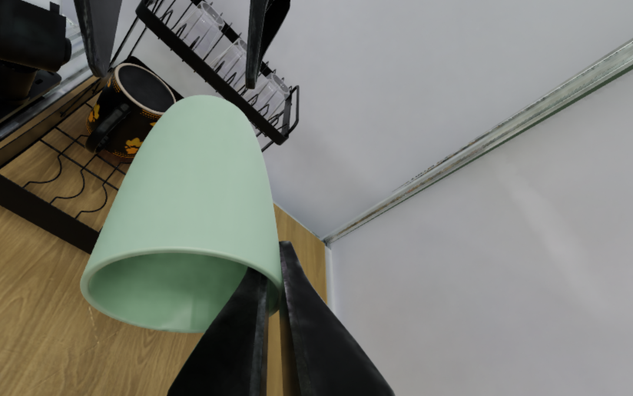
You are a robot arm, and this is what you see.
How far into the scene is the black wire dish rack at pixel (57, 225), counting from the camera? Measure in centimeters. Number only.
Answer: 34.8
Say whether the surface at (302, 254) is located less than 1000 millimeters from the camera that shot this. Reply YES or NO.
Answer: YES
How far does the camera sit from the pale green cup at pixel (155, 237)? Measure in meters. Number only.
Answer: 0.093
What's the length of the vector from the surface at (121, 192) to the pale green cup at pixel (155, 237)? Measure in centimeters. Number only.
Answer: 3.8
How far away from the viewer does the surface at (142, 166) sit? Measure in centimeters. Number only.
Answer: 12.0
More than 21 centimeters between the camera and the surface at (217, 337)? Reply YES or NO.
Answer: NO
